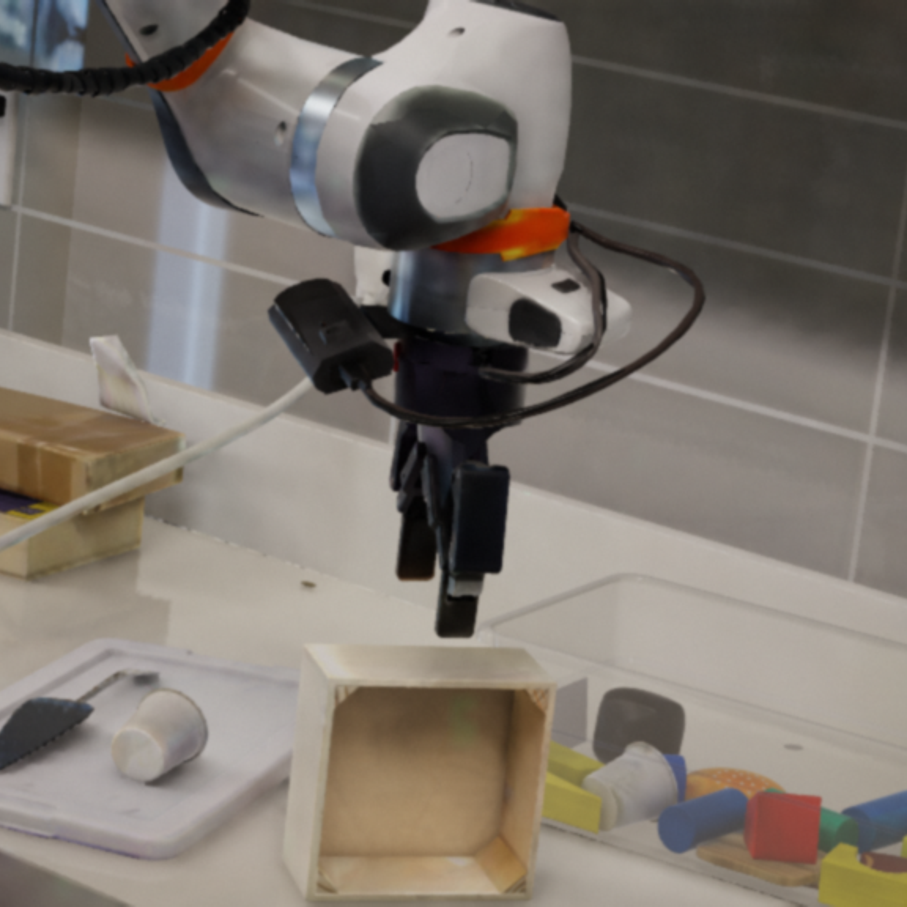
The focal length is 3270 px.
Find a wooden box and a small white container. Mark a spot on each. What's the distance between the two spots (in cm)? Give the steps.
Wooden box: pixel (462, 795), depth: about 189.6 cm
Small white container: pixel (164, 729), depth: about 194.3 cm
Offset across the image: about 18.0 cm
Depth offset = 194.3 - 189.6 = 4.7 cm
Straight-line distance = sqrt(offset across the image^2 + depth offset^2) = sqrt(18.0^2 + 4.7^2) = 18.6 cm
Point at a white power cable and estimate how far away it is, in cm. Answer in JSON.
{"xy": [37, 525], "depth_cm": 219.1}
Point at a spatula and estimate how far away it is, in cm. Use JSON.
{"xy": [27, 731], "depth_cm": 199.0}
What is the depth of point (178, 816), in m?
1.892
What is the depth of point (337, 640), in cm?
231.2
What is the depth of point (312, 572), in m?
2.474
